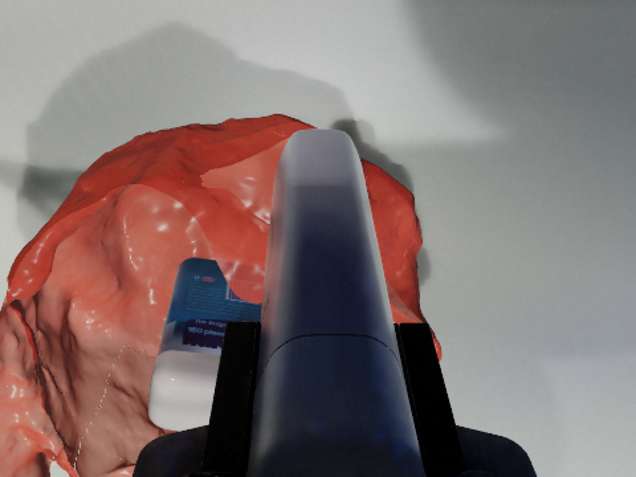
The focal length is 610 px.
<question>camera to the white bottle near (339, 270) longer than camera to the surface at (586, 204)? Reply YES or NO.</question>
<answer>NO</answer>
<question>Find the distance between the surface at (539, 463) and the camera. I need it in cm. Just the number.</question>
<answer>46.8</answer>
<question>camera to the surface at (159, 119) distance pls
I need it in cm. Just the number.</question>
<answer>30.5</answer>
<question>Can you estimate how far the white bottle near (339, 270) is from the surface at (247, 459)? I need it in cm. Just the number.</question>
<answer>3.9</answer>
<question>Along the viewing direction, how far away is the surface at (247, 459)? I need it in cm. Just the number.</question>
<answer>9.7</answer>
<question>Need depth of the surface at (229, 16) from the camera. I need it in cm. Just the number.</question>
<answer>27.9</answer>
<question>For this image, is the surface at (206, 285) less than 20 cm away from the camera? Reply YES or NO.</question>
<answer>NO</answer>
